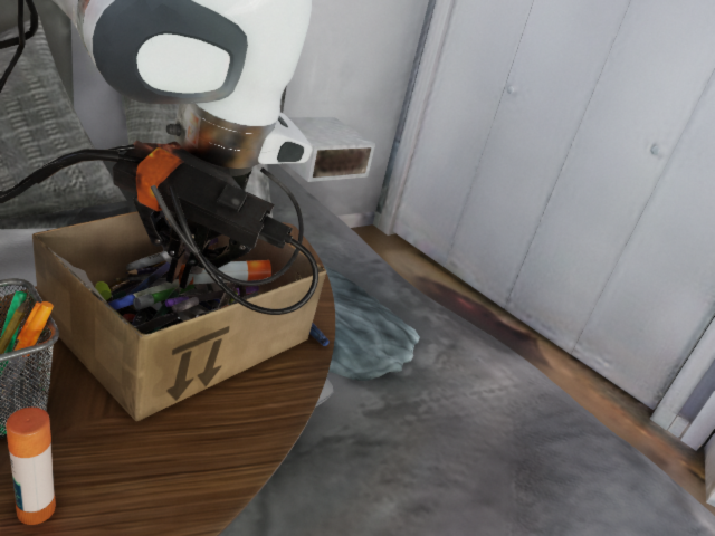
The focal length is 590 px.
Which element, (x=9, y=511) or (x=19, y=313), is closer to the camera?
(x=9, y=511)

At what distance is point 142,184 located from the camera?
0.484 m

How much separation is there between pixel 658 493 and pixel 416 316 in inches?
28.92

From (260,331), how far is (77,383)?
189mm

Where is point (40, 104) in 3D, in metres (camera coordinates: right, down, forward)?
(-0.805, -0.416, 1.499)

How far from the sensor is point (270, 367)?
673mm

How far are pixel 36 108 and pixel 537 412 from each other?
1469 mm

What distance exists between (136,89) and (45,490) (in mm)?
313

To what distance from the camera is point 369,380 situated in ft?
4.630

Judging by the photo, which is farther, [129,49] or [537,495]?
[537,495]

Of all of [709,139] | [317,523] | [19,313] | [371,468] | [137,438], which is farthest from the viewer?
[709,139]

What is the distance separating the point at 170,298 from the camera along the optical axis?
652mm

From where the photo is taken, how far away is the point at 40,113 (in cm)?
149.7

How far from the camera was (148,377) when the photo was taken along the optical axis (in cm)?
54.7

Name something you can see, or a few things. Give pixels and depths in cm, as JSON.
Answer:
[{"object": "orange marker", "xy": [27, 332], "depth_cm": 49.4}, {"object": "mesh container", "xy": [3, 432], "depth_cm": 52.6}]

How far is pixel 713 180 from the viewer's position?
202.7 centimetres

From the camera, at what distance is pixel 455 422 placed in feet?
4.436

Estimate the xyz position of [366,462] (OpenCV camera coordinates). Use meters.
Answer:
(0.019, 0.394, 1.193)
